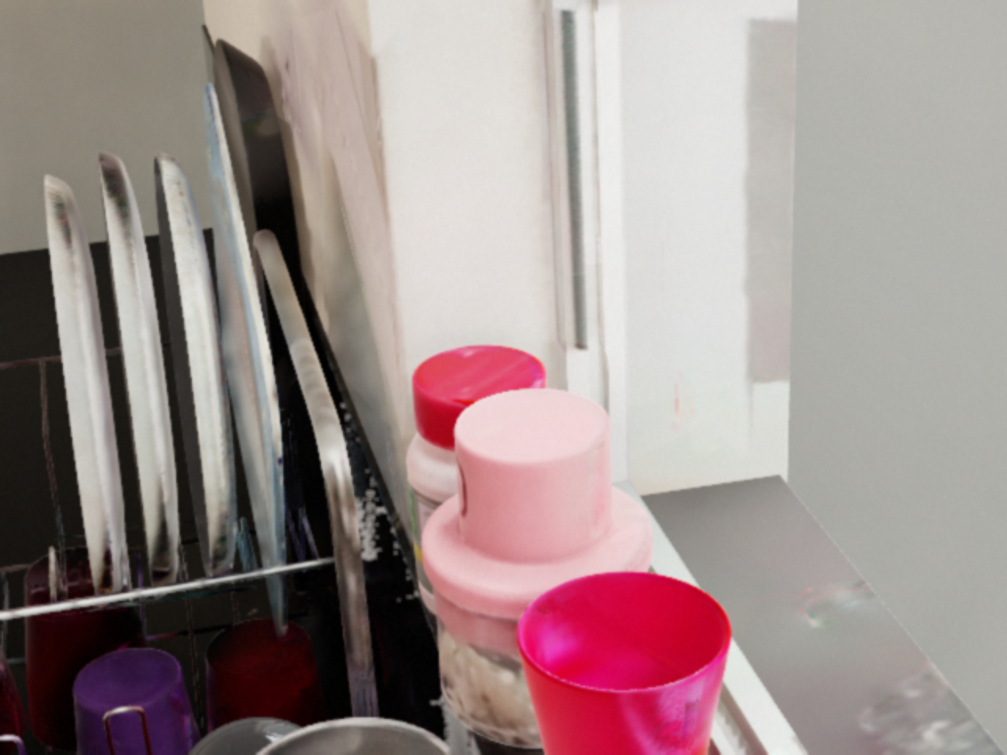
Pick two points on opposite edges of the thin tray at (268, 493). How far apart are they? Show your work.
Actual size ≈ 23.3 cm
Opposite edges: (203, 90), (281, 564)
Apparent size = √((281 − 203)² + (564 − 90)²) = 480 px
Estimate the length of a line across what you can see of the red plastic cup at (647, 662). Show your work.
Actual size ≈ 6.7 cm
Opposite edges: (522, 662), (726, 662)
Apparent size = 726 − 522 = 204 px
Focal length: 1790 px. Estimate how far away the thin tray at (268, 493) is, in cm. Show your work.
Distance from the camera = focal length × actual size ÷ apparent size = 1790 × 23.3 ÷ 480 = 86.9 cm
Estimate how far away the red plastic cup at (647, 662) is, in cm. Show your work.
Distance from the camera = focal length × actual size ÷ apparent size = 1790 × 6.7 ÷ 204 = 58.8 cm
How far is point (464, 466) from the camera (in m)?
0.66
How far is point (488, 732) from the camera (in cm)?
68.5
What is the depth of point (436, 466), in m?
0.73
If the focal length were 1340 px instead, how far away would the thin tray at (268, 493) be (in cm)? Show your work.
Distance from the camera = focal length × actual size ÷ apparent size = 1340 × 23.3 ÷ 480 = 65.0 cm
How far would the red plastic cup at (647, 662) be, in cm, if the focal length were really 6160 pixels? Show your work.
Distance from the camera = focal length × actual size ÷ apparent size = 6160 × 6.7 ÷ 204 = 202.3 cm
